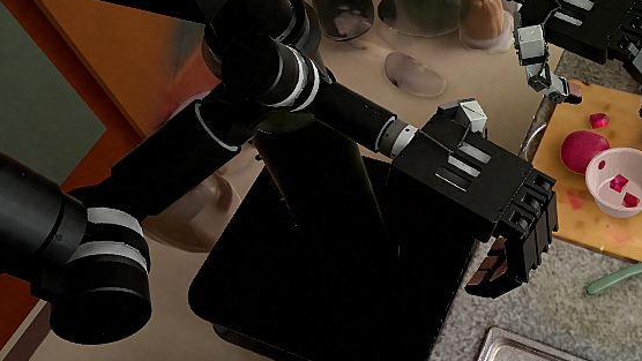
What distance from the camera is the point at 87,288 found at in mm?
711

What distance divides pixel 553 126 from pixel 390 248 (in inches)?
20.05

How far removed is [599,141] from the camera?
1069mm

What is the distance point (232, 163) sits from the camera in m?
2.26

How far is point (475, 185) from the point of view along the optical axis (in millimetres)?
700

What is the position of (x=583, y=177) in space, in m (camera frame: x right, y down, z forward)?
(0.459, -0.007, 1.109)

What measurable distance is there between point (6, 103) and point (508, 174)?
62.69 inches

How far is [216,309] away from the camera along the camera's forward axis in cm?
157.8

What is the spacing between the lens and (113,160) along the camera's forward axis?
90.57 inches

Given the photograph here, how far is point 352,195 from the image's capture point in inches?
49.22

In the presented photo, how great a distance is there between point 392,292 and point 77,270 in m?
0.88

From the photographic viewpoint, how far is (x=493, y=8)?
2.25 meters

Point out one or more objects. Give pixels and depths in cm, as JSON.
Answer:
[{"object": "green handled paring knife", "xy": [639, 267], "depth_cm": 99.1}]

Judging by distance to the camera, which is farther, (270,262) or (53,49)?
(53,49)

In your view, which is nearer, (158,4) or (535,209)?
(535,209)

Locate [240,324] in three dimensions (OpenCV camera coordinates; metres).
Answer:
(-0.175, 0.327, 1.540)

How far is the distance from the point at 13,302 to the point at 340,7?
1483 millimetres

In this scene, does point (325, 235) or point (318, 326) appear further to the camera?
point (318, 326)
